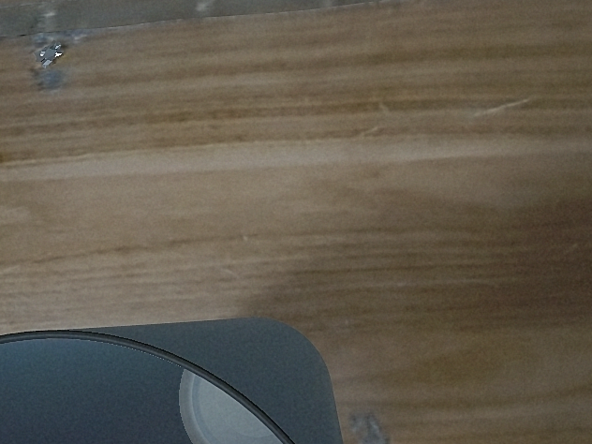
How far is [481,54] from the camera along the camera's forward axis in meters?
0.242

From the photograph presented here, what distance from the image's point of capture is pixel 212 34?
10.06 inches

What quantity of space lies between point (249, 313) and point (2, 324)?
0.120 m

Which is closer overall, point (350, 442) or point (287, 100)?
point (350, 442)

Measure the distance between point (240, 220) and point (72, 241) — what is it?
8.2 cm

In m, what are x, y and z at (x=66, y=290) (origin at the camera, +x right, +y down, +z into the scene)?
(-0.109, 0.033, 0.247)

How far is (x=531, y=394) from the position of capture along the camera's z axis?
0.731 feet

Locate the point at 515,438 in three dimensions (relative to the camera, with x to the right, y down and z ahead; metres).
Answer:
(0.097, 0.095, 0.221)

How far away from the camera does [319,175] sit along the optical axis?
0.242 meters

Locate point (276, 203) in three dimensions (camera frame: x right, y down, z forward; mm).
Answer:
(-9, -9, 243)

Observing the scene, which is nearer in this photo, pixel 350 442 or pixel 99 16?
pixel 350 442

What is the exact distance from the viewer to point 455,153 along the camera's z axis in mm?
238

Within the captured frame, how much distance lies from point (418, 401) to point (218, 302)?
10.1 cm

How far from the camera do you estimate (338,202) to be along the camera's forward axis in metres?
0.240

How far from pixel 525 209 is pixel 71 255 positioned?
21.6 centimetres

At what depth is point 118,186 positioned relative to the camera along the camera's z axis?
251 millimetres

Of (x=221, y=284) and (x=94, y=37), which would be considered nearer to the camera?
(x=221, y=284)

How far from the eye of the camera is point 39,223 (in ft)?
0.827

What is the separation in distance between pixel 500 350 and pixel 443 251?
0.051 meters

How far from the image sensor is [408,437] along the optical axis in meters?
0.225

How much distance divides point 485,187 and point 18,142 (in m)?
0.229
